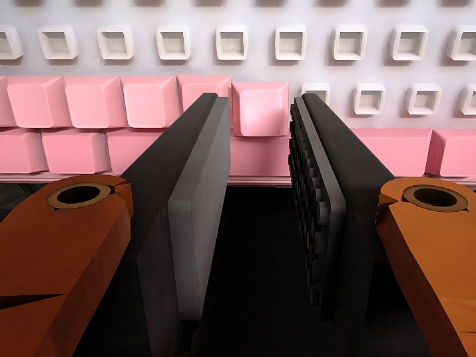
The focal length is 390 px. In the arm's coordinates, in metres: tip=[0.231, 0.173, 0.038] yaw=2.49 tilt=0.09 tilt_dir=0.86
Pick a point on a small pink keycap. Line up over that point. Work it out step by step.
Small pink keycap: pixel (84, 94)
Going straight down, the gripper lands at: (260, 114)
Offset right in the picture ≈ -0.057 m
Offset up in the picture ≈ 0.004 m
Picture right, in the arm's axes = (cos(yaw), sin(yaw)) = (cos(2.49), sin(2.49)) = (-0.795, 0.606)
Picture up, in the arm's axes = (-sin(yaw), cos(yaw)) = (-0.606, -0.795)
Move = offset right * picture right + offset up * picture up = -0.057 * (-0.795, 0.606) + 0.004 * (-0.606, -0.795) = (0.043, -0.038) m
Target = tip + move = (0.231, 0.173) + (0.043, -0.038) = (0.274, 0.135) m
Distance to move = sqrt(0.043^2 + (-0.038)^2) = 0.057 m
Lined up to begin with (within 0.02 m)? 0.057 >= 0.02, so no
